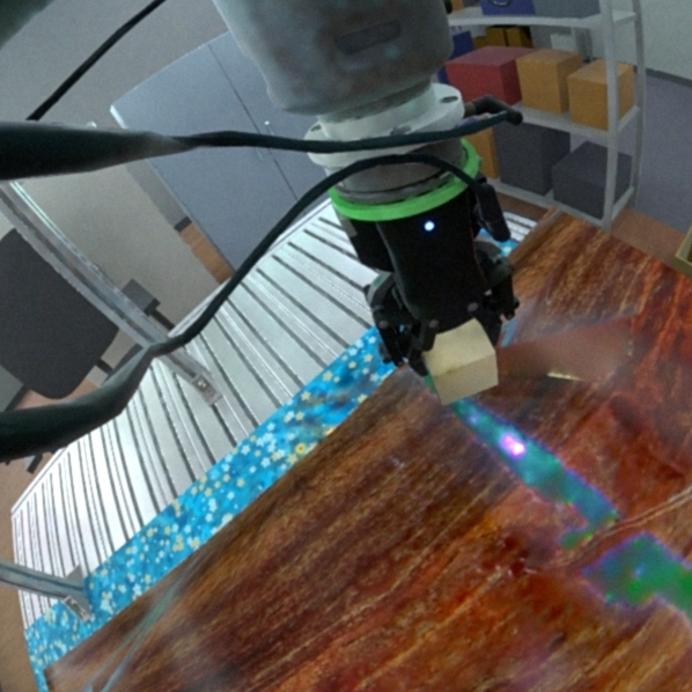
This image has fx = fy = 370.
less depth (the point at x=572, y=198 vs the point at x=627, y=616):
the point at x=627, y=616
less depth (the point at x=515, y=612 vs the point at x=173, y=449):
the point at x=515, y=612
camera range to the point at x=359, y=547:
33.8 cm
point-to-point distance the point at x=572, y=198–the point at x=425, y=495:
149.3 cm
